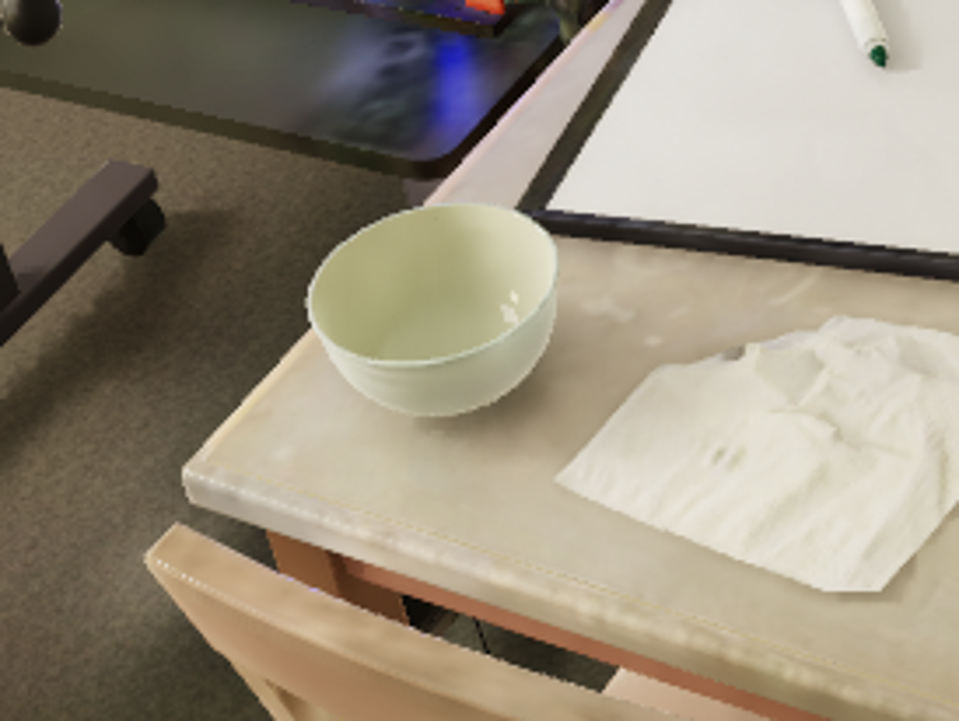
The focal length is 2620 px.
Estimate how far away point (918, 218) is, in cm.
158.8
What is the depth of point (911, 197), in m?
1.604
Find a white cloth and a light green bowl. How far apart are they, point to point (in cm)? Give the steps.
White cloth: at (817, 442), depth ≈ 147.4 cm
Light green bowl: at (453, 299), depth ≈ 162.6 cm
Offset across the image ≈ 21.7 cm
Depth offset = 162.6 − 147.4 = 15.2 cm
Distance = √(offset across the image² + depth offset²) = √(21.7² + 15.2²) = 26.5 cm
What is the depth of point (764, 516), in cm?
144.9
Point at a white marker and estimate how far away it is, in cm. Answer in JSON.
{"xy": [873, 26], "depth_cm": 170.9}
